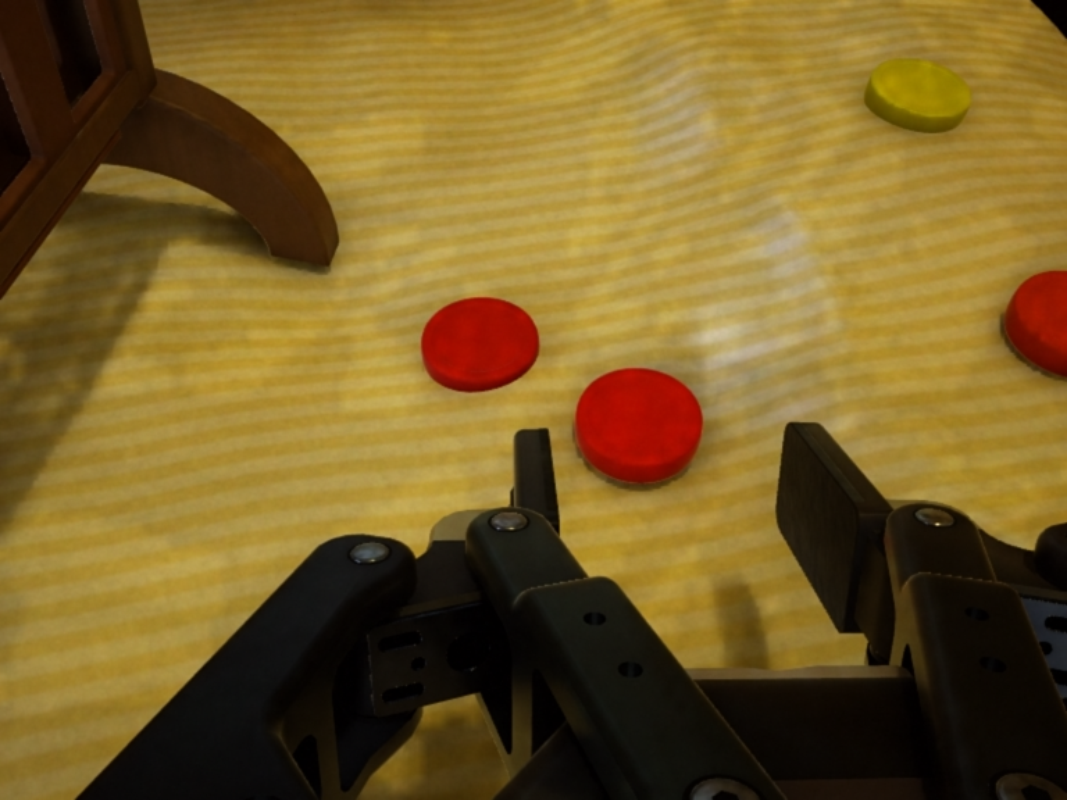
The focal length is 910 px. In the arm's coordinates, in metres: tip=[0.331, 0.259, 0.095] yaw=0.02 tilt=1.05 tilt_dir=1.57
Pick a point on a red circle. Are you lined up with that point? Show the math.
Red circle: pixel (611, 431)
Going straight down, the gripper lands at: (629, 585)
Offset right in the picture ≈ -0.002 m
Offset up in the picture ≈ 0.037 m
Picture right, in the arm's axes = (cos(yaw), sin(yaw)) = (cos(0.02), sin(0.02)) = (1.000, 0.020)
Picture up, in the arm's axes = (-sin(yaw), cos(yaw)) = (-0.020, 1.000)
Move = offset right · picture right + offset up · picture up = -0.002 · (1.000, 0.020) + 0.037 · (-0.020, 1.000) = (-0.003, 0.037) m
New position = tip + move = (0.331, 0.259) + (-0.003, 0.037) = (0.328, 0.296) m
Length of the move = √((-0.003)² + 0.037²) = 0.037 m
Lined up (within 0.02 m)? 0.037 ≥ 0.02, so no
